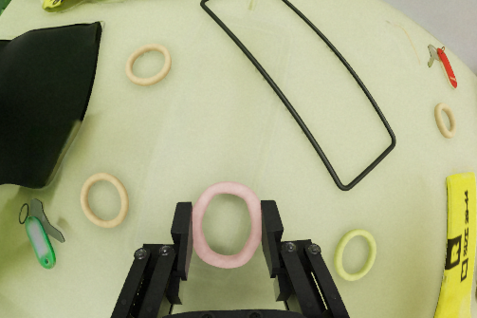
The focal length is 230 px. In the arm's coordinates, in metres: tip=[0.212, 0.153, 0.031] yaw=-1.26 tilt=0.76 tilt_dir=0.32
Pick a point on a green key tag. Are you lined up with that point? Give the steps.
Green key tag: pixel (38, 237)
Spot straight below the gripper: (225, 210)
Gap right in the picture ≈ -0.155 m
Gap up in the picture ≈ -0.028 m
Picture right, in the arm's axes = (cos(yaw), sin(yaw)) = (cos(-1.26), sin(-1.26)) = (0.306, -0.952)
Picture up, in the arm's axes = (-sin(yaw), cos(yaw)) = (0.952, 0.306)
Move = gap right × picture right + gap up × picture up = -0.155 × (0.306, -0.952) + (-0.028) × (0.952, 0.306) = (-0.074, 0.139) m
New position = tip + move = (0.212, 0.153) + (-0.074, 0.139) = (0.138, 0.292) m
Distance to move = √((-0.074)² + 0.139²) = 0.157 m
Lined up (within 0.02 m)? 0.157 ≥ 0.02, so no
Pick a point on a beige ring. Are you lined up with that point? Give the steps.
Beige ring: pixel (168, 64)
Spot straight below the gripper: (225, 210)
Gap right in the picture ≈ -0.041 m
Gap up in the picture ≈ 0.105 m
Picture right, in the arm's axes = (cos(yaw), sin(yaw)) = (cos(-1.26), sin(-1.26)) = (0.306, -0.952)
Picture up, in the arm's axes = (-sin(yaw), cos(yaw)) = (0.952, 0.306)
Move = gap right × picture right + gap up × picture up = -0.041 × (0.306, -0.952) + 0.105 × (0.952, 0.306) = (0.087, 0.071) m
New position = tip + move = (0.212, 0.153) + (0.087, 0.071) = (0.299, 0.224) m
Distance to move = √(0.087² + 0.071²) = 0.112 m
Lined up (within 0.02 m)? 0.112 ≥ 0.02, so no
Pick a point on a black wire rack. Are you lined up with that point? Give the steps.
Black wire rack: pixel (340, 187)
Spot straight below the gripper: (225, 210)
Gap right in the picture ≈ 0.083 m
Gap up in the picture ≈ 0.014 m
Picture right, in the arm's axes = (cos(yaw), sin(yaw)) = (cos(-1.26), sin(-1.26)) = (0.306, -0.952)
Picture up, in the arm's axes = (-sin(yaw), cos(yaw)) = (0.952, 0.306)
Move = gap right × picture right + gap up × picture up = 0.083 × (0.306, -0.952) + 0.014 × (0.952, 0.306) = (0.039, -0.075) m
New position = tip + move = (0.212, 0.153) + (0.039, -0.075) = (0.251, 0.078) m
Distance to move = √(0.039² + (-0.075)²) = 0.085 m
Lined up (within 0.02 m)? 0.085 ≥ 0.02, so no
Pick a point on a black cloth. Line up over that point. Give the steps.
Black cloth: pixel (11, 121)
Spot straight below the gripper: (225, 210)
Gap right in the picture ≈ -0.186 m
Gap up in the picture ≈ 0.072 m
Picture right, in the arm's axes = (cos(yaw), sin(yaw)) = (cos(-1.26), sin(-1.26)) = (0.306, -0.952)
Picture up, in the arm's axes = (-sin(yaw), cos(yaw)) = (0.952, 0.306)
Move = gap right × picture right + gap up × picture up = -0.186 × (0.306, -0.952) + 0.072 × (0.952, 0.306) = (0.012, 0.199) m
New position = tip + move = (0.212, 0.153) + (0.012, 0.199) = (0.224, 0.352) m
Distance to move = √(0.012² + 0.199²) = 0.199 m
Lined up already (within 0.02 m)? 0.199 ≥ 0.02, so no
